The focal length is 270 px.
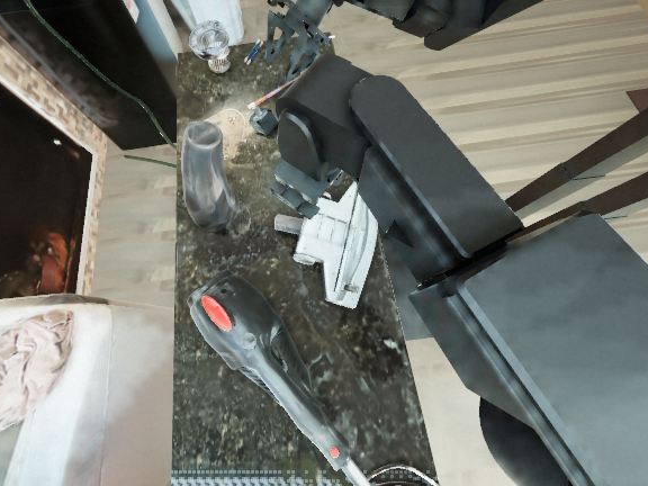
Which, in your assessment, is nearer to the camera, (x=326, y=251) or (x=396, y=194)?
(x=396, y=194)

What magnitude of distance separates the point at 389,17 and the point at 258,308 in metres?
0.62

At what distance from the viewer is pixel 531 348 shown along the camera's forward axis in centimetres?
13.2

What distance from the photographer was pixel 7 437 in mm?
461

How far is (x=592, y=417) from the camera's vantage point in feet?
0.41

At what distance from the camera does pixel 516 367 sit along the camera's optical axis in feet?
0.43

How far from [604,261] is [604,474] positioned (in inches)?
3.48

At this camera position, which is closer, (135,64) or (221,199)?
(221,199)

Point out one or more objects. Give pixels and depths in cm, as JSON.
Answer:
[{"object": "vacuum filter", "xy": [200, 41], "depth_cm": 54.6}, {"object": "pink cloth", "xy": [0, 390], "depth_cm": 46.5}, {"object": "gray tapered cylinder", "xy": [203, 201], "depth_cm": 40.9}]

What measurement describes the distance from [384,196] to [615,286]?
125 millimetres

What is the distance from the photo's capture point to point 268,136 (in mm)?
337

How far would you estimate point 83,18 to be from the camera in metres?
0.96

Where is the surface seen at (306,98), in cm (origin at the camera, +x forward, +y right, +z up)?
(21.5, -1.6, 11.7)

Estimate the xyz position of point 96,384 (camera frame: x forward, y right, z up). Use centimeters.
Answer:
(55.7, -52.4, -32.3)

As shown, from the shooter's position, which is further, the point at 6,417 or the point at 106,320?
the point at 106,320

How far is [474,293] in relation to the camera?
0.14 meters

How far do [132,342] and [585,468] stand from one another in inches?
35.11

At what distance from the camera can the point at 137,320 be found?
2.459ft
